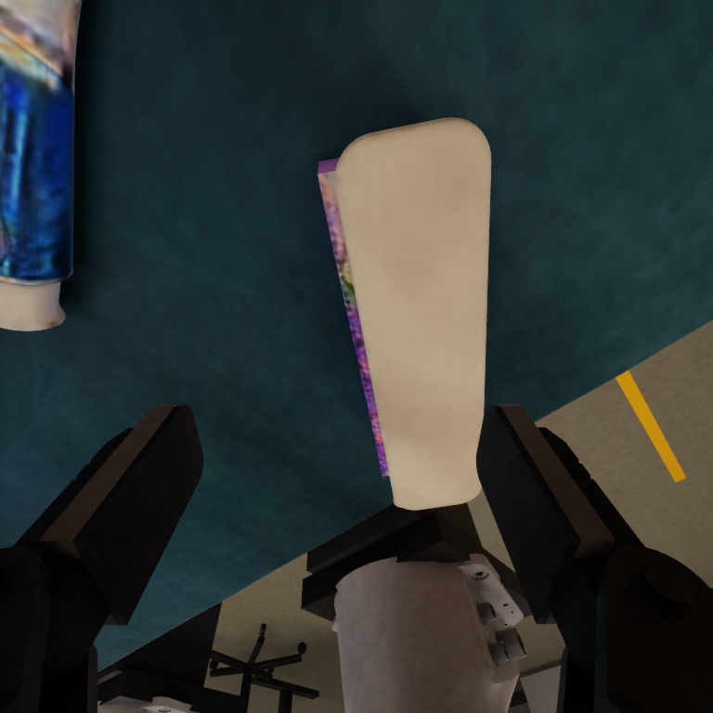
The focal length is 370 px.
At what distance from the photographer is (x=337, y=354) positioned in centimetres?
23.6

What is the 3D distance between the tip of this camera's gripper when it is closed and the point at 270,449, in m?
0.204

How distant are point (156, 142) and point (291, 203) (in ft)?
0.209

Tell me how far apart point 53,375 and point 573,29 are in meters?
0.326

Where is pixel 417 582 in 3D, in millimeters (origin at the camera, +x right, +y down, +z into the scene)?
(53, 197, 322)

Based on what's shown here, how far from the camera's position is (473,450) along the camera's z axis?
0.194 meters

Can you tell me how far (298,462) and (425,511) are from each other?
149 mm

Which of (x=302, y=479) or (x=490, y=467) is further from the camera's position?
(x=302, y=479)

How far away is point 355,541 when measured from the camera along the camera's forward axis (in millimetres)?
367

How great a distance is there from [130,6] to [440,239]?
149 mm

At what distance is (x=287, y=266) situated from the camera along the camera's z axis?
202mm

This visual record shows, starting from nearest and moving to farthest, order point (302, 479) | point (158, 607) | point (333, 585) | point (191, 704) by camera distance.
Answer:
1. point (302, 479)
2. point (333, 585)
3. point (158, 607)
4. point (191, 704)

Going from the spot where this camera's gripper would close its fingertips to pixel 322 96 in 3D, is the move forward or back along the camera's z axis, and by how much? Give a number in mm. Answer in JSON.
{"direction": "forward", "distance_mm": 68}

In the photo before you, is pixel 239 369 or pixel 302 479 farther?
pixel 302 479

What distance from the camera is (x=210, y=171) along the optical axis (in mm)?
174

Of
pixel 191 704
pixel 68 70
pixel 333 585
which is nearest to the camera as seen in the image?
pixel 68 70

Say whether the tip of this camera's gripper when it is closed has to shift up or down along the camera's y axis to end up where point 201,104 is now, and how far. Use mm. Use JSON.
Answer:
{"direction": "up", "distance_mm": 128}

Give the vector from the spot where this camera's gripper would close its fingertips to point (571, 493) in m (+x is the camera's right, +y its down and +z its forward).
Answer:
(0.040, 0.004, -0.031)

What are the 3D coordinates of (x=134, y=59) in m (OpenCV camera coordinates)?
(-0.090, -0.120, 0.150)

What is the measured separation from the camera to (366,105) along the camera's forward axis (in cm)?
16.3

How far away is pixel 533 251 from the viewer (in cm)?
20.5

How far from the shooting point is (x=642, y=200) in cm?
19.3

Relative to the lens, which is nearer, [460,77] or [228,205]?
[460,77]

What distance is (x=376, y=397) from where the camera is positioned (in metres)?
0.171

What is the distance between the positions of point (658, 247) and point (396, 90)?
0.168m

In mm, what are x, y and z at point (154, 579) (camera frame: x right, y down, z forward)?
(-204, 226, 375)

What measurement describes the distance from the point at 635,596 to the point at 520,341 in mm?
209
